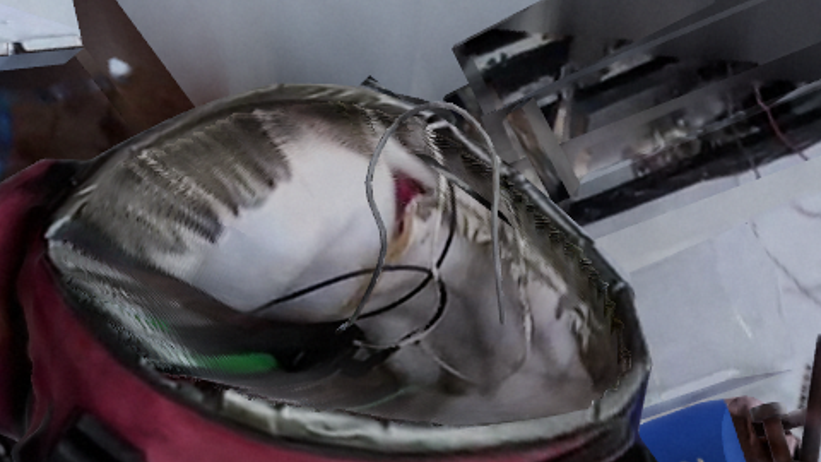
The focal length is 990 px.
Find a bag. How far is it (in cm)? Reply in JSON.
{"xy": [454, 396], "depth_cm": 60.1}
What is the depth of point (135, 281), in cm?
48.9
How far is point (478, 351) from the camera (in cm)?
65.0
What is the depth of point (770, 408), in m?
0.69
